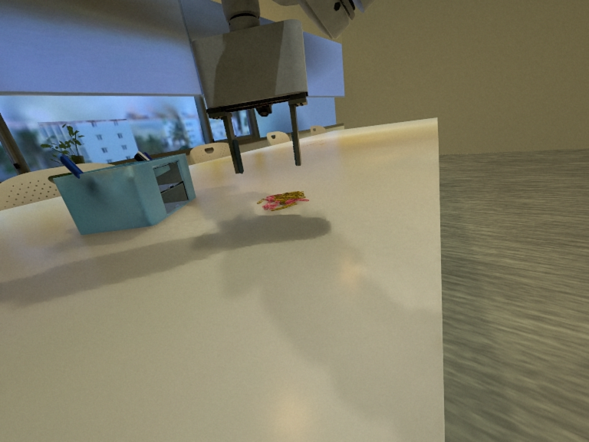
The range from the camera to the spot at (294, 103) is 36 cm.
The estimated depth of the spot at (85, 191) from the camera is 40 cm.
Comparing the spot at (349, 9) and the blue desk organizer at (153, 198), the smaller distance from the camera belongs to the spot at (349, 9).
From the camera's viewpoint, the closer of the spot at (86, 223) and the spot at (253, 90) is the spot at (253, 90).
